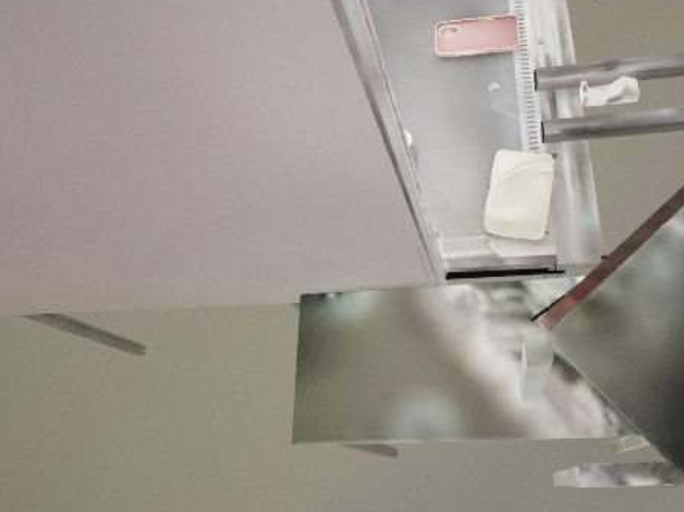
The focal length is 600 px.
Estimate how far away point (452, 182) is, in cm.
106.1
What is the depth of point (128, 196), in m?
0.71
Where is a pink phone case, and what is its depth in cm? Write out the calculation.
Position in the image: (483, 36)
Opposite edges: (435, 40), (519, 31)
Size in the image = sqrt((519 - 435)^2 + (40 - 31)^2) = 84 px
Actual size: about 16.5 cm
Depth = focal length * actual size / size in the image = 600 * 16.5 / 84 = 117.9 cm
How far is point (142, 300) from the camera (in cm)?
112.3
